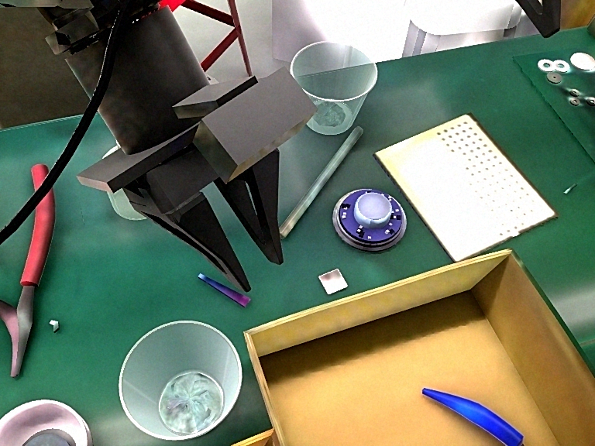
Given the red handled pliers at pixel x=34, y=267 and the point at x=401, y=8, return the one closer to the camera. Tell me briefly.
The red handled pliers at pixel x=34, y=267 is closest.
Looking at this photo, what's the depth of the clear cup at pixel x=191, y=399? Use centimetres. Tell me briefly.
Its depth is about 40.1 centimeters.
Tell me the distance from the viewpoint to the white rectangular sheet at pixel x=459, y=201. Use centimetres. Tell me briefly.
Close to 50.9 centimeters.
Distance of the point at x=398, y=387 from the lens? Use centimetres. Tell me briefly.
Estimated at 41.9 centimeters.
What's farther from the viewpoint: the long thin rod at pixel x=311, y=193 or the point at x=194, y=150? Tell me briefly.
The long thin rod at pixel x=311, y=193 lies farther out.
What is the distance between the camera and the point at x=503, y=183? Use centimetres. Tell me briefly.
It's about 52.2 centimeters away.
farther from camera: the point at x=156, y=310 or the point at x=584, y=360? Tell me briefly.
The point at x=156, y=310 is further.
